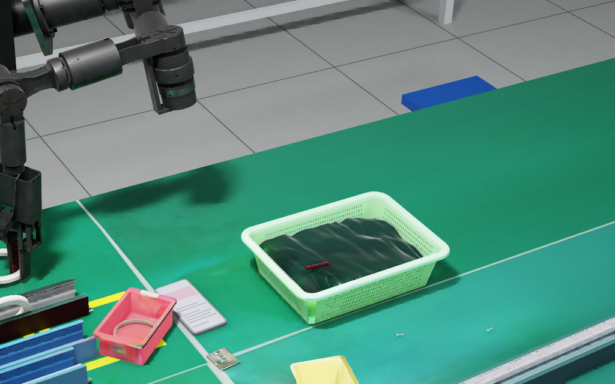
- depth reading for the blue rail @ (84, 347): 2.19 m
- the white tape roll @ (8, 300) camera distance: 2.19 m
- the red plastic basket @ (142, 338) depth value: 2.27 m
